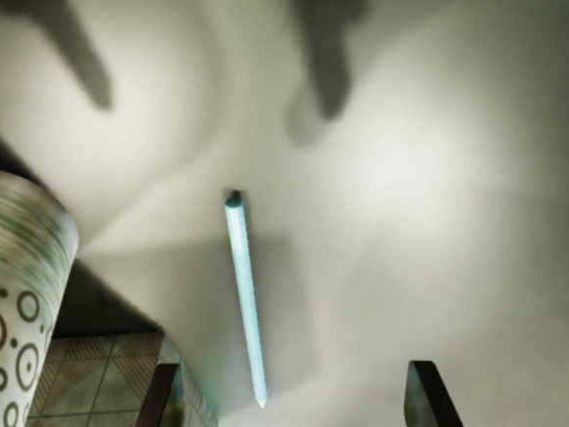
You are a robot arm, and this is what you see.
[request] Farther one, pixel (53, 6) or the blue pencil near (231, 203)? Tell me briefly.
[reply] Looks like the blue pencil near (231, 203).
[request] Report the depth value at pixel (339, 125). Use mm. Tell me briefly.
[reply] It's about 159 millimeters away.
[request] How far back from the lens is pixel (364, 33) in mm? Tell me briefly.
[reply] Close to 138 millimeters.
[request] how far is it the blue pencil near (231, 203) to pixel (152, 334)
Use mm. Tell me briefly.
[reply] About 106 millimeters apart.
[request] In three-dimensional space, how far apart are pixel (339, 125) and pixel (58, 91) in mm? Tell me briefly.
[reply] approx 94 millimeters
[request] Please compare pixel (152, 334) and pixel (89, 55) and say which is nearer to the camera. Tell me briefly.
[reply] Pixel (89, 55) is closest.
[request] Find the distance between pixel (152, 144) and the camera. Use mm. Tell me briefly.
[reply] Depth: 166 millimeters.
